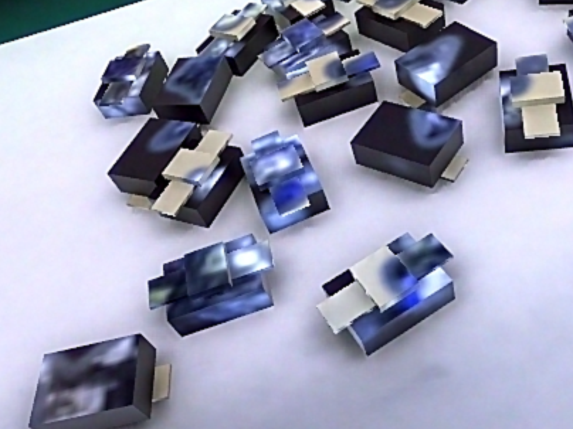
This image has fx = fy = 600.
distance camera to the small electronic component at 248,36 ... 23.0 centimetres
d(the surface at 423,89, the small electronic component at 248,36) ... 7.6 centimetres
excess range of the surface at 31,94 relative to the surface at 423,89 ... 7.8 centimetres
